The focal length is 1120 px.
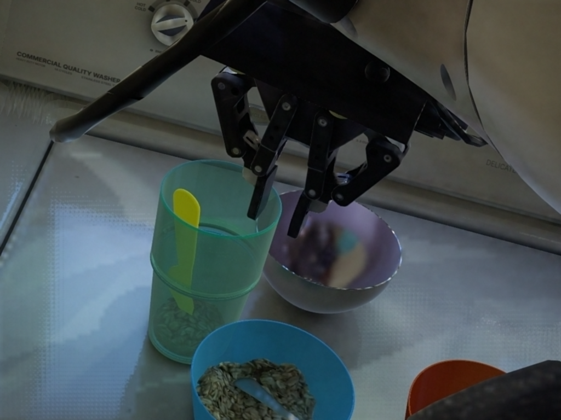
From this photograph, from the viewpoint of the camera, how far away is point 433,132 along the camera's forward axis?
593 mm

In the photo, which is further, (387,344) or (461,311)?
(461,311)

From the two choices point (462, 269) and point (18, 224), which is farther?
point (462, 269)

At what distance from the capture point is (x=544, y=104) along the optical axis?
0.826 feet

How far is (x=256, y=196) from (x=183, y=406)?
16.9cm

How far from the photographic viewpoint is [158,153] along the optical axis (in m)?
1.054

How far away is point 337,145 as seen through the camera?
717 mm

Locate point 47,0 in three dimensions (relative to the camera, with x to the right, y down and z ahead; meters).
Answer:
(-0.216, -0.195, 1.035)

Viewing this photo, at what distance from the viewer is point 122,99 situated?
0.507 meters

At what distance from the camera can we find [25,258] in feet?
2.941

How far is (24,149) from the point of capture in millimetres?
1008

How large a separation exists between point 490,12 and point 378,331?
0.661 meters

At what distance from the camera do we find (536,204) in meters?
1.089

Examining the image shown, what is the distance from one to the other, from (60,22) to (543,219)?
1.663ft

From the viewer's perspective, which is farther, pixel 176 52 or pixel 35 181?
pixel 35 181

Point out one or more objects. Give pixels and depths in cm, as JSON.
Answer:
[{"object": "yellow utensil", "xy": [183, 204], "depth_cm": 73.8}, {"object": "spoon", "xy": [243, 384], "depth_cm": 81.6}, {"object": "oats", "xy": [207, 383], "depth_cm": 80.2}]

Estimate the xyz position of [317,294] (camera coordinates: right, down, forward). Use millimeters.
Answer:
(29, 65, 860)

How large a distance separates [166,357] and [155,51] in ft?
1.091
